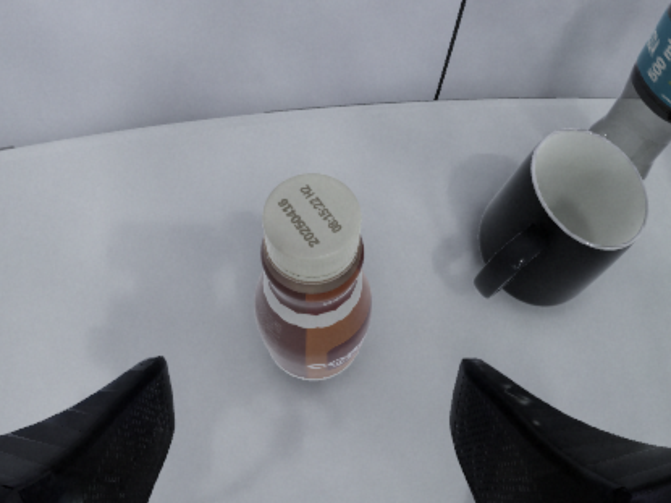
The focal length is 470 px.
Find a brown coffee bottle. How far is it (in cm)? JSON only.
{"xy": [306, 340], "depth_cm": 19.7}
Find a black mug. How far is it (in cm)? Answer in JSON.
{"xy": [531, 235], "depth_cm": 24.2}
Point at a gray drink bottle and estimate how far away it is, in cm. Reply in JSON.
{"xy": [665, 107], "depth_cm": 24.3}
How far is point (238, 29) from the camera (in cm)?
29.8
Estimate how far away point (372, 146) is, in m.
0.36
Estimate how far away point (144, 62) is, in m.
0.31
